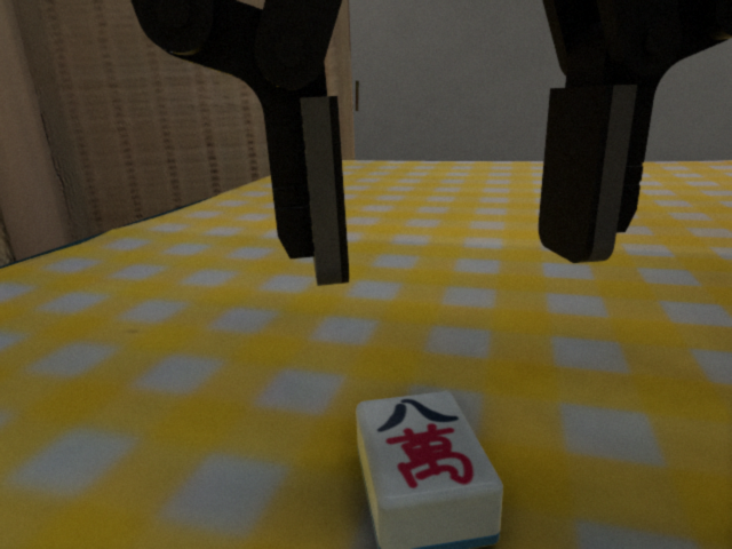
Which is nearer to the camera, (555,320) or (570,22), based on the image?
(570,22)

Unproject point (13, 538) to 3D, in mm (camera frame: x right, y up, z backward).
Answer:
(-94, -70, -132)

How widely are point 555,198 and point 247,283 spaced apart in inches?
8.95

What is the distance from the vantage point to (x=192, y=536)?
5.14 inches

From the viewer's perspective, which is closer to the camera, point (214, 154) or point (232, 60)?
point (232, 60)

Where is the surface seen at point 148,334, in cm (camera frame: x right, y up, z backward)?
(-10.8, -3.0, -24.6)

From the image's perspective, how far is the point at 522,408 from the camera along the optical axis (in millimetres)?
178

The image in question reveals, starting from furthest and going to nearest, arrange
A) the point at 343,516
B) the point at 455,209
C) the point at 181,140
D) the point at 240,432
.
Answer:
the point at 181,140
the point at 455,209
the point at 240,432
the point at 343,516

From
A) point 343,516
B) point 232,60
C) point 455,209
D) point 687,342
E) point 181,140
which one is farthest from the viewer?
point 181,140

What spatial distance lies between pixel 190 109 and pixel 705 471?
827 mm

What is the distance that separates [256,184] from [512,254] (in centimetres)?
40.6

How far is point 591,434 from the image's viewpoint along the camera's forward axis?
16.3cm

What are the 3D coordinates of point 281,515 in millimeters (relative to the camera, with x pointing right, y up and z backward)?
(-23, -66, -136)

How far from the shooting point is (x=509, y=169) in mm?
699

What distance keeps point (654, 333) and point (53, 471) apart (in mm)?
244

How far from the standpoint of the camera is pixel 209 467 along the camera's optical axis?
155 mm

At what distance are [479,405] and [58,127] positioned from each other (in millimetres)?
840

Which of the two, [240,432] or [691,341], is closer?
[240,432]

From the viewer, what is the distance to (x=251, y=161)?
33.25 inches

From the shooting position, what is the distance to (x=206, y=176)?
840 millimetres

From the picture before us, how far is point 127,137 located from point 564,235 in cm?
83.6

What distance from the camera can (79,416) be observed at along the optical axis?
183 millimetres

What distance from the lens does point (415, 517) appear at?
117 mm
